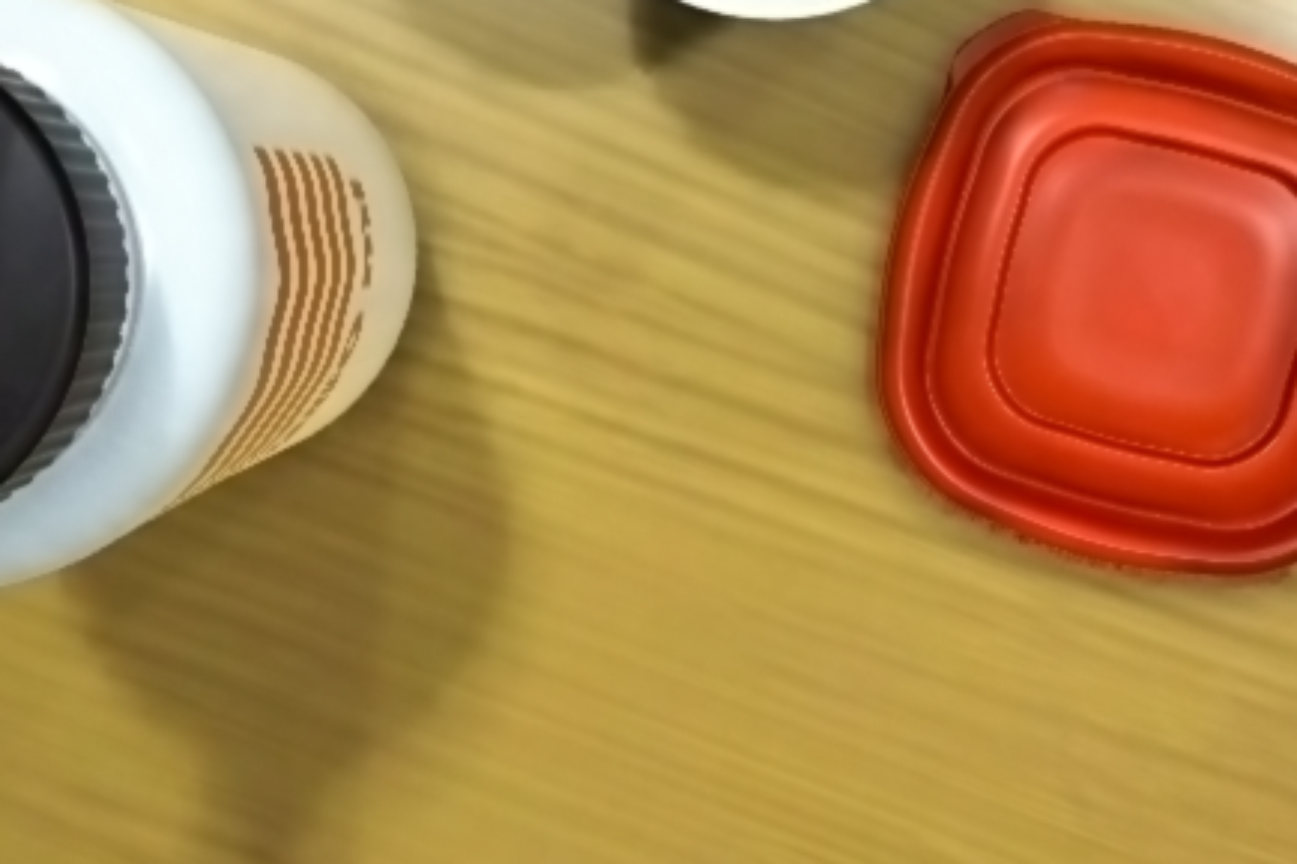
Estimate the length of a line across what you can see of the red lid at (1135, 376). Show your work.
Physical size ≈ 11.4 cm
Opposite edges: (1090, 558), (1220, 39)
Size in pixels = √((1220 − 1090)² + (558 − 39)²) = 535 px
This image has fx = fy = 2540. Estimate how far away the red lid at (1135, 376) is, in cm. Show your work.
Distance from the camera = focal length × physical size / size in pixels = 2540 × 11.4 / 535 = 54.1 cm
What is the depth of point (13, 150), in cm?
32.0
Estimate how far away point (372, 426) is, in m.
0.555
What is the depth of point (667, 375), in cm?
55.5
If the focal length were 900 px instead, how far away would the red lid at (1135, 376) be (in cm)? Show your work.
Distance from the camera = focal length × physical size / size in pixels = 900 × 11.4 / 535 = 19.2 cm
